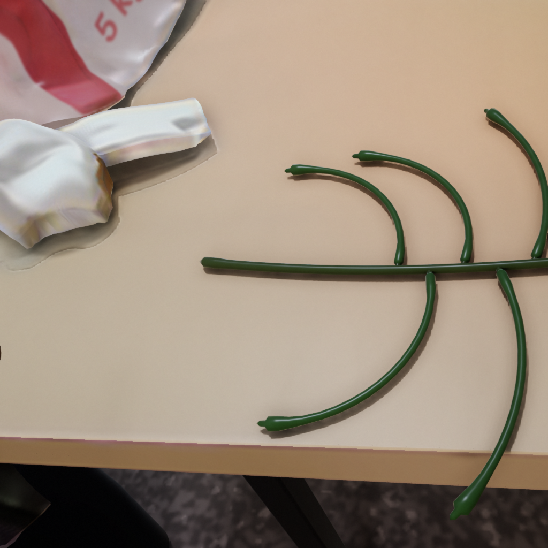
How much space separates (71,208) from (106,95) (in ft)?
0.23

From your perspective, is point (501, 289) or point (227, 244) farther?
point (227, 244)

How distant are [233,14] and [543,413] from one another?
0.22 meters

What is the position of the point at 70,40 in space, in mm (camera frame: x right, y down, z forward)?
(-84, -97, 264)

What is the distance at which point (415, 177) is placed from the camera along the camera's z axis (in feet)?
0.60

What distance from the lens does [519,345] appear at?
136mm

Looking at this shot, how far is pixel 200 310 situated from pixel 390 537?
0.82 m

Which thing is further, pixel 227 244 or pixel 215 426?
pixel 227 244

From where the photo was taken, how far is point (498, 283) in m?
0.15

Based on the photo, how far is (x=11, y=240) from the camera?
220mm

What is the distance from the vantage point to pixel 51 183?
0.644 ft

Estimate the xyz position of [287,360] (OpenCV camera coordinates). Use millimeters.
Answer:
(3, 21, 155)

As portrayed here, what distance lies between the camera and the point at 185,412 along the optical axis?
153 millimetres

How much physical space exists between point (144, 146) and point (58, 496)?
603 mm

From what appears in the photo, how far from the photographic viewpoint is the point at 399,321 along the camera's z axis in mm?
153

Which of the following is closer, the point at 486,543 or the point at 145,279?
the point at 145,279

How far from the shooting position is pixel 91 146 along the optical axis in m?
0.21
